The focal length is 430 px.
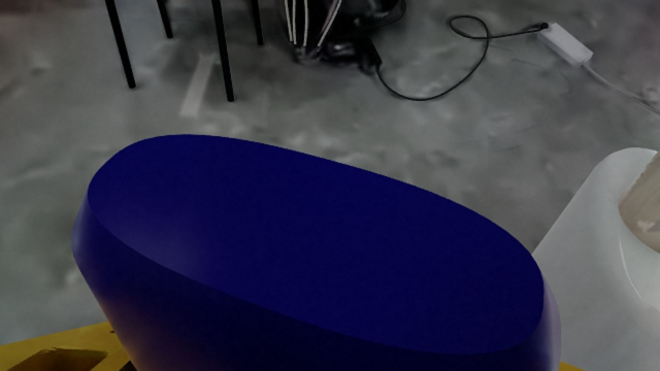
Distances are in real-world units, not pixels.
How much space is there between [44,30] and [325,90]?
1104mm

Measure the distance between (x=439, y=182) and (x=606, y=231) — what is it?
3.425 ft

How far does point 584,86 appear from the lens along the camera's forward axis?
4.738 ft

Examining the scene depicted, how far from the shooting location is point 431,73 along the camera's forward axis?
4.848ft

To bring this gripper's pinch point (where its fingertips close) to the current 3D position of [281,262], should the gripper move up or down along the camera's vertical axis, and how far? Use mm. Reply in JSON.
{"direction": "up", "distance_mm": 26}

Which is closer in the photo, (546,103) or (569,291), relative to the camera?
(569,291)

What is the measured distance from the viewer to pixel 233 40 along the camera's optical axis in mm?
1595

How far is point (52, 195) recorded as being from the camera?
110.9 cm

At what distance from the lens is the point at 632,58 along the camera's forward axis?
5.107 feet

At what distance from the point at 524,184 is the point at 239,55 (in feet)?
3.365

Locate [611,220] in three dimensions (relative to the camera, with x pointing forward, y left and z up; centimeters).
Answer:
(13.3, -8.6, -1.1)

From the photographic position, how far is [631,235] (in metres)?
0.128

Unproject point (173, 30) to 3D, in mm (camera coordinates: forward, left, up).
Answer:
(1635, 588, 584)

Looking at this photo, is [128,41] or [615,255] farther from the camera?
[128,41]

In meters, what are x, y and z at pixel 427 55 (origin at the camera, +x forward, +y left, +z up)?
(1.551, -0.348, 0.466)

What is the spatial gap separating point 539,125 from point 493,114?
0.137 meters

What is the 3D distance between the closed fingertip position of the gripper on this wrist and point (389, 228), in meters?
0.061

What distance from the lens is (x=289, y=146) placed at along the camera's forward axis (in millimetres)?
1236

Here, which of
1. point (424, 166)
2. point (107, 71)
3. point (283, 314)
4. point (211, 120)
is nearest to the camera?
point (283, 314)

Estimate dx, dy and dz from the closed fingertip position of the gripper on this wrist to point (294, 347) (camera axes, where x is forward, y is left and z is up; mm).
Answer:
(-59, 0, 20)

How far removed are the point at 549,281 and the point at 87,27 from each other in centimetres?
189.3

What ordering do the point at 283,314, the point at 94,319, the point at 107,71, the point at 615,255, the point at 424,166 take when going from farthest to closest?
the point at 107,71 → the point at 424,166 → the point at 94,319 → the point at 615,255 → the point at 283,314

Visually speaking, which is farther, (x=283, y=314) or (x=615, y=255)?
(x=615, y=255)

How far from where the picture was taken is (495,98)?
4.575 ft

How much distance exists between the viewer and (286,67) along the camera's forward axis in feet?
4.886

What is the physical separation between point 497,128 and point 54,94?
138.2 centimetres

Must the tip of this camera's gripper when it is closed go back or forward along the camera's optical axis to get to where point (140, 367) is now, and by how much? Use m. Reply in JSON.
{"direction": "back", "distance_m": 0.041}
